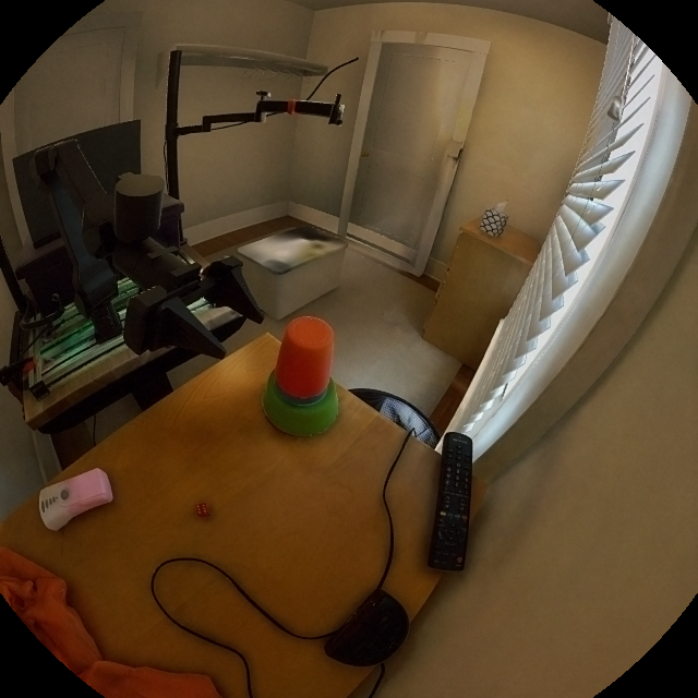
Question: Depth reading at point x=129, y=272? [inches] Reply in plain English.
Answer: It's about 10.5 in away.

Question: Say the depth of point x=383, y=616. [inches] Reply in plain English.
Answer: It's about 8.4 in away.

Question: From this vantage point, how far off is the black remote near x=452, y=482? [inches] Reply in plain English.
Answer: Its depth is about 14.2 in.

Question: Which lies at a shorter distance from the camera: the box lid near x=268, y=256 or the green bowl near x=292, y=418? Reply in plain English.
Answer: Should be the green bowl.

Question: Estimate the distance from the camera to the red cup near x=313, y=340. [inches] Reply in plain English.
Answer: The camera is 13.0 in from the red cup near x=313, y=340.

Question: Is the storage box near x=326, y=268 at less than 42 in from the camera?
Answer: Nope

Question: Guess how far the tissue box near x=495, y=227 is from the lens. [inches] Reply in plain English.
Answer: It's about 52.0 in away.

